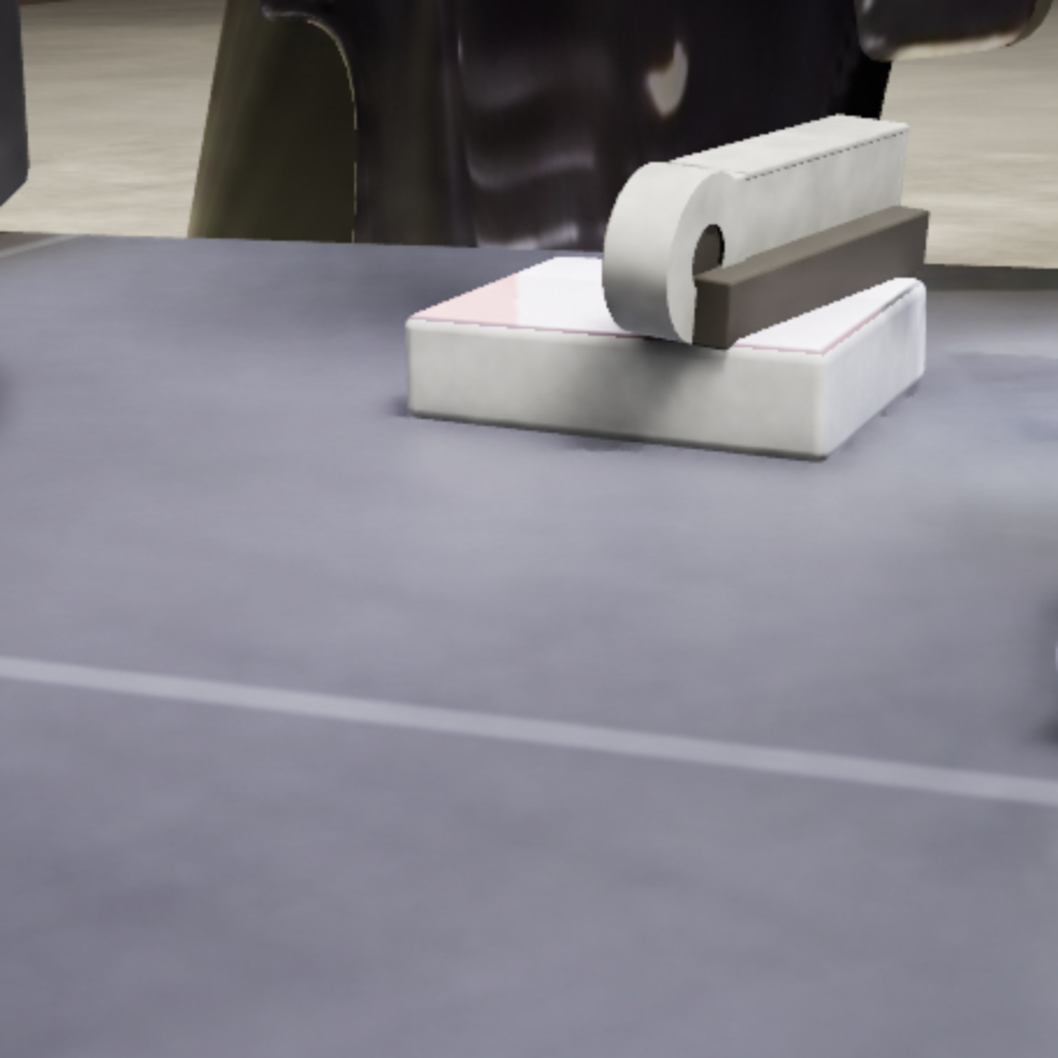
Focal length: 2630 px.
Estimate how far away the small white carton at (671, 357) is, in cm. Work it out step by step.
True span ≈ 10.7 cm
Opposite edges: (405, 341), (923, 374)
Span in pixels = sqrt((923 - 405)^2 + (374 - 341)^2) = 519 px
Distance from the camera = focal length * true span / span in pixels = 2630 * 10.7 / 519 = 54.2 cm
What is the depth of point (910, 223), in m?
0.549
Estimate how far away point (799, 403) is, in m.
0.483
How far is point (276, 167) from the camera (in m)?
0.946
